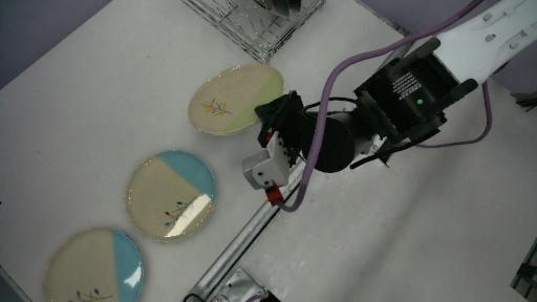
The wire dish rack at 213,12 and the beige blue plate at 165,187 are 42.4 centimetres apart.
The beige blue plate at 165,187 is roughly 20.9 centimetres across.
